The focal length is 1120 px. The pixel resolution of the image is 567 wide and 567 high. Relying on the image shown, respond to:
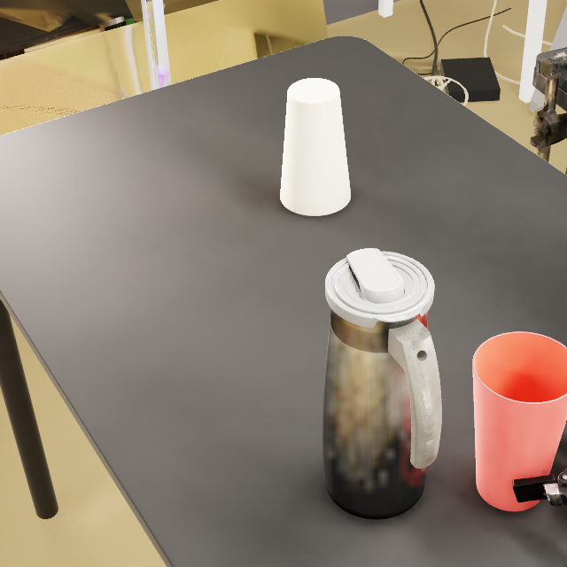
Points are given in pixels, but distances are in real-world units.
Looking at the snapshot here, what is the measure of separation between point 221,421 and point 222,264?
253mm

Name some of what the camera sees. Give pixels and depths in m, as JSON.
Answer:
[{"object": "silver metal jug", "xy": [389, 391], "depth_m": 0.902}, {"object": "white cup", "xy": [314, 110], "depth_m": 1.289}]

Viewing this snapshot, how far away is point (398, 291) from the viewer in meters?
0.871

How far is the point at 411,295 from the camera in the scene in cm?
87.6

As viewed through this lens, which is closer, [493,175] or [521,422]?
[521,422]

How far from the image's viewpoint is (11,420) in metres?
1.710

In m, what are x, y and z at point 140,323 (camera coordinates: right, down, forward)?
(-0.155, 0.044, 1.219)

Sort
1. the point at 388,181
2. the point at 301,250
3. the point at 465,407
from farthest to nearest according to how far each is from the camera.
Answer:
1. the point at 388,181
2. the point at 301,250
3. the point at 465,407

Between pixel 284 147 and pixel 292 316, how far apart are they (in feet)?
0.774

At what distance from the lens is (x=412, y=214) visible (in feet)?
4.470

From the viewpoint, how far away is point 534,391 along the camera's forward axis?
991 mm

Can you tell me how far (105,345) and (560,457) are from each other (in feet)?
1.571

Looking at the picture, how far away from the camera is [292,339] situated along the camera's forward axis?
119.0 centimetres

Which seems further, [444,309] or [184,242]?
[184,242]

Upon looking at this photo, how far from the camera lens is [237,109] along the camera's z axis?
5.175ft

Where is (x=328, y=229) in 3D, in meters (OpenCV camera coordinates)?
(0.054, -0.065, 1.345)

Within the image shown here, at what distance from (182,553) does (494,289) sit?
47.8cm

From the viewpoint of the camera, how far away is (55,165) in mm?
1478
